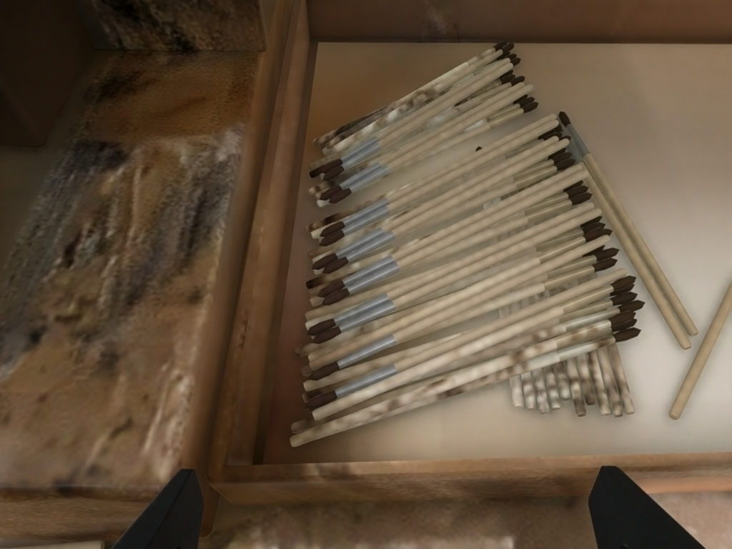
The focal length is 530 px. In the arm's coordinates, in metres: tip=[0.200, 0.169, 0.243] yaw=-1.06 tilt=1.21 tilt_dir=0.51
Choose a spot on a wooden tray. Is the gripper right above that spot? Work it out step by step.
Wooden tray: at (313, 485)
Where the gripper would land: below the picture
Gap right in the picture ~ -0.030 m
Gap up in the picture ~ 0.026 m
Picture right, in the arm's axes = (cos(yaw), sin(yaw)) = (cos(-1.06), sin(-1.06)) = (0.489, -0.872)
Picture up, in the arm's axes = (-sin(yaw), cos(yaw)) = (0.872, 0.489)
Move = gap right * picture right + gap up * picture up = -0.030 * (0.489, -0.872) + 0.026 * (0.872, 0.489) = (0.008, 0.039) m
Target = tip + move = (0.200, 0.169) + (0.008, 0.039) = (0.208, 0.208) m
Length of the move = sqrt(0.008**2 + 0.039**2) = 0.040 m
Lined up (within 0.02 m)? 0.040 >= 0.02, so no
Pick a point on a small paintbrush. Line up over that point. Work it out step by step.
Small paintbrush: at (414, 144)
Where the gripper would land: below the picture
Gap right in the picture ~ 0.029 m
Gap up in the picture ~ 0.270 m
Picture right, in the arm's axes = (cos(yaw), sin(yaw)) = (cos(-1.06), sin(-1.06)) = (0.489, -0.872)
Picture up, in the arm's axes = (-sin(yaw), cos(yaw)) = (0.872, 0.489)
Move = gap right * picture right + gap up * picture up = 0.029 * (0.489, -0.872) + 0.270 * (0.872, 0.489) = (0.250, 0.107) m
Target = tip + move = (0.200, 0.169) + (0.250, 0.107) = (0.450, 0.276) m
Length of the move = sqrt(0.250**2 + 0.107**2) = 0.272 m
Lined up to begin with (within 0.02 m)? 0.272 >= 0.02, so no
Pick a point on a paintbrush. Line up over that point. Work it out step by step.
Paintbrush: at (564, 309)
Where the gripper would land: below the picture
Gap right in the picture ~ 0.106 m
Gap up in the picture ~ 0.125 m
Picture right, in the arm's axes = (cos(yaw), sin(yaw)) = (cos(-1.06), sin(-1.06)) = (0.489, -0.872)
Picture up, in the arm's axes = (-sin(yaw), cos(yaw)) = (0.872, 0.489)
Move = gap right * picture right + gap up * picture up = 0.106 * (0.489, -0.872) + 0.125 * (0.872, 0.489) = (0.161, -0.031) m
Target = tip + move = (0.200, 0.169) + (0.161, -0.031) = (0.361, 0.138) m
Length of the move = sqrt(0.161**2 + (-0.031)**2) = 0.164 m
Lined up to begin with (within 0.02 m)? 0.164 >= 0.02, so no
